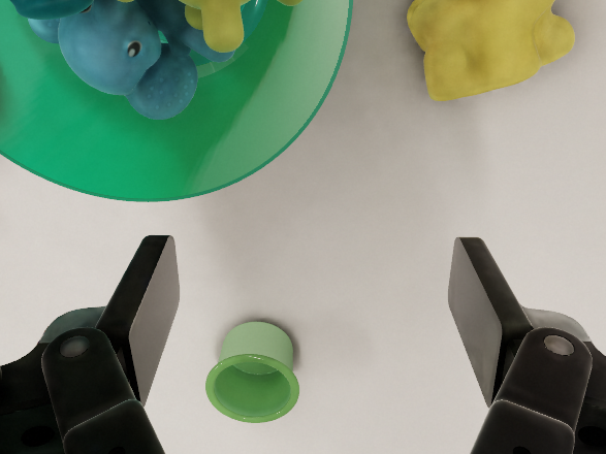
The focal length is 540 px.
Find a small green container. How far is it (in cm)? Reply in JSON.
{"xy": [251, 370], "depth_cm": 34.8}
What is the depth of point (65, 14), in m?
0.18
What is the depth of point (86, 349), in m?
0.10
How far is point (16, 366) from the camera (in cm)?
10.1
